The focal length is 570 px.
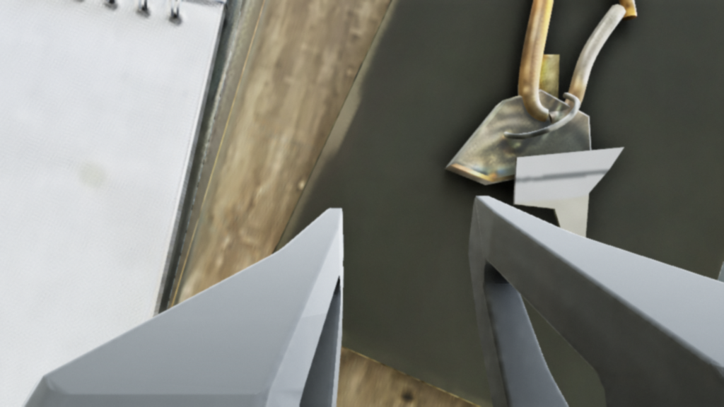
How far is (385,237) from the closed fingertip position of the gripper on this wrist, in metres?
0.074

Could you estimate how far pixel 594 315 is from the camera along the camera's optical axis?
6.0 centimetres

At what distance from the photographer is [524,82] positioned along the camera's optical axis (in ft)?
0.644

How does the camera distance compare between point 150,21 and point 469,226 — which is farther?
point 150,21

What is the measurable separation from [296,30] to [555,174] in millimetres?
116

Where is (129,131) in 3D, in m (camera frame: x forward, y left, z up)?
(0.220, 0.090, 0.028)

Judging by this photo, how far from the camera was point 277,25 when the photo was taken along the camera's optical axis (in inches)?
9.05

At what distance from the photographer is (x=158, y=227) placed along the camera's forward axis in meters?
0.217

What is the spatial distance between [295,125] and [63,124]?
87mm

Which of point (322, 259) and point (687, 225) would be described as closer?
point (322, 259)

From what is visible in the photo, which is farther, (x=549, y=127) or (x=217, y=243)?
(x=217, y=243)

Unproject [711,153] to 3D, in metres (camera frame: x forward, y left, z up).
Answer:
(0.214, -0.130, 0.019)

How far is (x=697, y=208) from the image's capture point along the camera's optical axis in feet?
0.689

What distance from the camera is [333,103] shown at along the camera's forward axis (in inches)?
9.02

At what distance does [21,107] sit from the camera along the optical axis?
0.711ft

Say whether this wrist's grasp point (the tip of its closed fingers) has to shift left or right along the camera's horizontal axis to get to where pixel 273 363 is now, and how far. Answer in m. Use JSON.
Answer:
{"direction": "left", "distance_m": 0.017}

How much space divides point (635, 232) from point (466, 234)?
6.3 centimetres

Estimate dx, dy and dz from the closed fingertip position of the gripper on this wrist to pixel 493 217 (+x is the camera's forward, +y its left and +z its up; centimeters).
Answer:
(-2.1, -1.3, 0.3)

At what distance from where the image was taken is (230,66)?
0.791 ft

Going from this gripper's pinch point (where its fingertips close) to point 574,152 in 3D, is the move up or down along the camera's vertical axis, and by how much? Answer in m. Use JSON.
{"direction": "up", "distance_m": 0.022}

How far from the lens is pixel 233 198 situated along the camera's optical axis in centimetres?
21.9

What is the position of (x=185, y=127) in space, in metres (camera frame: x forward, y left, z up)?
(0.223, 0.069, 0.030)

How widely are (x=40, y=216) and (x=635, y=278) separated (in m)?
0.213

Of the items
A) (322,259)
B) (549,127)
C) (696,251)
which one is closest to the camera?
(322,259)

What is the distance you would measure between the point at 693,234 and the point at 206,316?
203 mm

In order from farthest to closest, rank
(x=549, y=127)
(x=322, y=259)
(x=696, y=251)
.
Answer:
(x=696, y=251)
(x=549, y=127)
(x=322, y=259)

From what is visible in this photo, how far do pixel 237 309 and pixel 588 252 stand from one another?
0.043 metres
